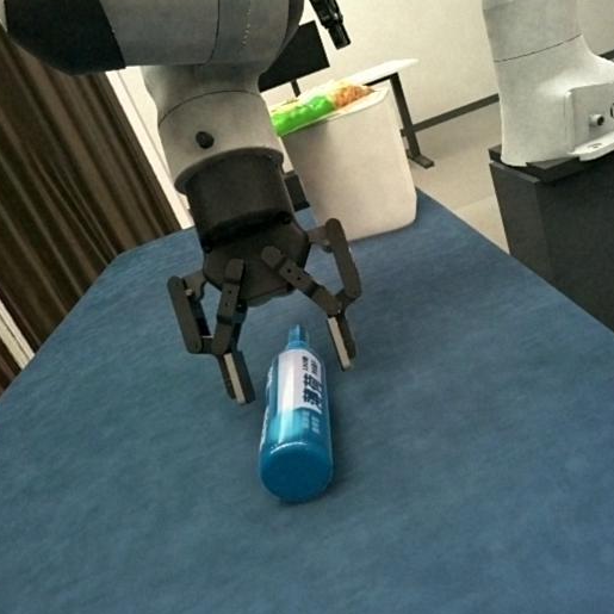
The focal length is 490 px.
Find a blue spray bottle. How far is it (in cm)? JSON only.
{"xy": [291, 427], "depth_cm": 29.6}
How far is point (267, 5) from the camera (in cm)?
29.8
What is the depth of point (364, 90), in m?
0.602
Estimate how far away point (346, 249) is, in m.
0.348
